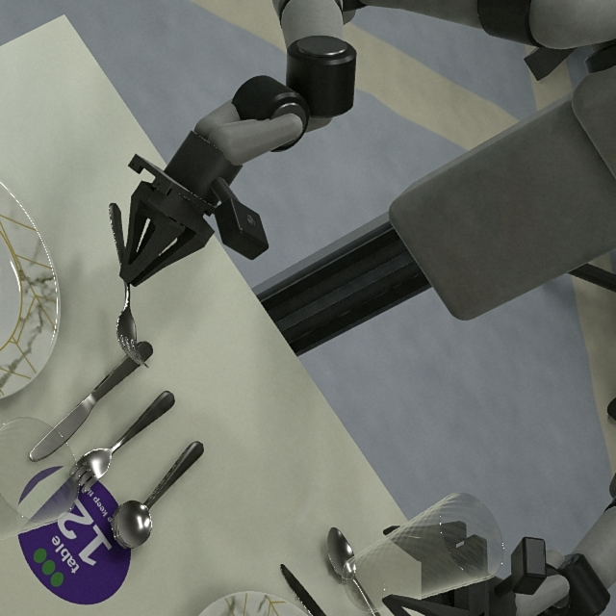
Tell me how wide the clear drinking glass at (x=425, y=548) is. Report lengths in cm. Spell it out.

seven centimetres

Let me know the length of the clear drinking glass at (x=425, y=548). Report lengths in cm. Spell it out.

sixteen centimetres

